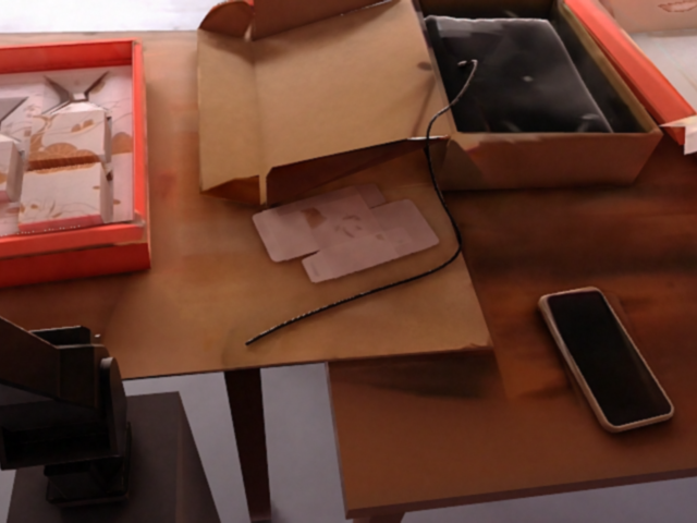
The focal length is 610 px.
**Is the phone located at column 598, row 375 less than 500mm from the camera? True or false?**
False

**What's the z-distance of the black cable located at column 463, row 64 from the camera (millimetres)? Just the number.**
852

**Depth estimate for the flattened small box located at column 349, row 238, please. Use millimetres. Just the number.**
720

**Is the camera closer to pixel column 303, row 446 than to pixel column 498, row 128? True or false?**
False

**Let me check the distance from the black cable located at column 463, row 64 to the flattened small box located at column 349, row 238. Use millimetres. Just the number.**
322

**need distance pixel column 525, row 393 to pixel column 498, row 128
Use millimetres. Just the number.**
351

